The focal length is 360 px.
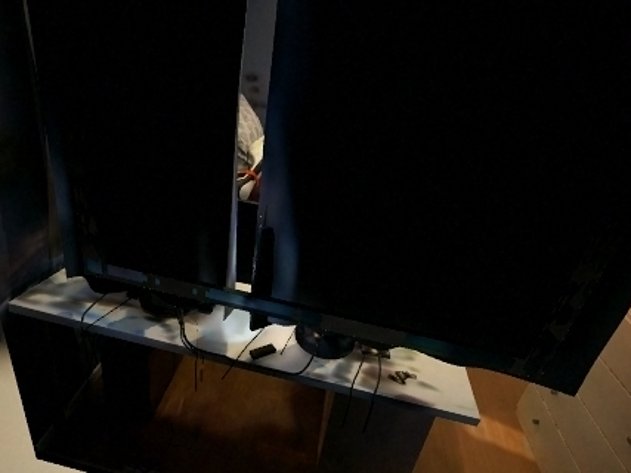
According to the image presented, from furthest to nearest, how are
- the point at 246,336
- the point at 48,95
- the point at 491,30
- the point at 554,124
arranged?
the point at 246,336, the point at 48,95, the point at 554,124, the point at 491,30

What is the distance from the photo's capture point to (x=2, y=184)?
1054 millimetres

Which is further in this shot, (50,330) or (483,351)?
(50,330)

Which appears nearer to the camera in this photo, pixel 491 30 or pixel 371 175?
pixel 491 30

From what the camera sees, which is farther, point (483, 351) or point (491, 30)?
point (483, 351)

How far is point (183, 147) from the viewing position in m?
0.900

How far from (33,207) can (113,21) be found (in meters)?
0.722

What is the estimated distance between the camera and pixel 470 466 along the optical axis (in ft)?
5.598

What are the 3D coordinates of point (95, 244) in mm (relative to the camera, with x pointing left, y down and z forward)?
(598, 22, 976)

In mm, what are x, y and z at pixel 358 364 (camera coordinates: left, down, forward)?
(-138, 409, 1154)

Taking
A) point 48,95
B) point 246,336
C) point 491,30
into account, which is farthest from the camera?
point 246,336

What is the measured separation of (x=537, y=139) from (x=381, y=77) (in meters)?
0.353

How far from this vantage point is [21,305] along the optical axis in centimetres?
114.0

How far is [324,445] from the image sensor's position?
1.405 meters

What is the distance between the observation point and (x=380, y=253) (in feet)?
3.039

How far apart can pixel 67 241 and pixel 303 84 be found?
2.765 feet

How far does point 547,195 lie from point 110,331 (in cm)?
126.3

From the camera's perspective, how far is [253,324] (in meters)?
1.047

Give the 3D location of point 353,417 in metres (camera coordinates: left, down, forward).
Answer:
(-0.142, 0.665, 1.325)

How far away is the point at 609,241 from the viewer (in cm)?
77.5

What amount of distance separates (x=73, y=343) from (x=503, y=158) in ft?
5.758

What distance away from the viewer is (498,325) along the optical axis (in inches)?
38.08

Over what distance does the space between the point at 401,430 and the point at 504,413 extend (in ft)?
3.513
